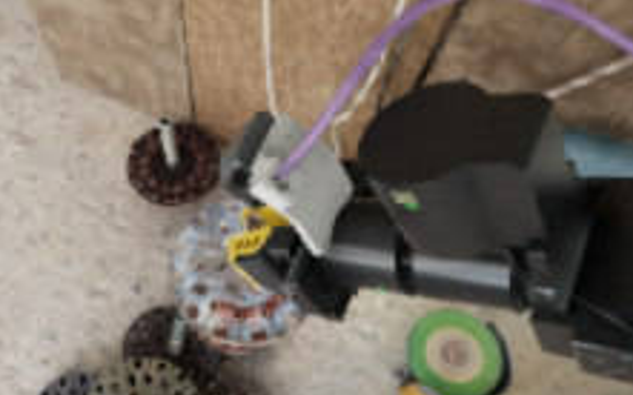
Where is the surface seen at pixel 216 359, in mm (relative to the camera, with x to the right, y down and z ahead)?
(-133, 209, 652)

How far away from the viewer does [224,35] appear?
23.81 inches

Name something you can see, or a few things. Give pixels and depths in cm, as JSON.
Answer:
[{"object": "grey stator", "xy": [244, 307], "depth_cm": 45.7}, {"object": "olive bare stator", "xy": [147, 393], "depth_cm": 57.4}]

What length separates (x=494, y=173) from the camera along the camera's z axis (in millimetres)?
221

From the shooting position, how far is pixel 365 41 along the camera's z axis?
1.786ft

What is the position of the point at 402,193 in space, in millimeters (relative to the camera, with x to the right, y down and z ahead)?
(31, 0, 233)

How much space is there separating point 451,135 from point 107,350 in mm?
582

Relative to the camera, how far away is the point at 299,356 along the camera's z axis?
694 mm

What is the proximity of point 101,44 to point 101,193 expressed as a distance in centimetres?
21.2

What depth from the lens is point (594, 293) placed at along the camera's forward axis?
249 mm

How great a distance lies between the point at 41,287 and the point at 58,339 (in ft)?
0.267

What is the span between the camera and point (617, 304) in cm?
23.9

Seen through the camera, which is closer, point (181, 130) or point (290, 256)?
point (290, 256)

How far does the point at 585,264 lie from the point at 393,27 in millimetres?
136

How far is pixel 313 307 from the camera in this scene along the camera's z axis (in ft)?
1.077

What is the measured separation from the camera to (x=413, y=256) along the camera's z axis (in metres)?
0.299
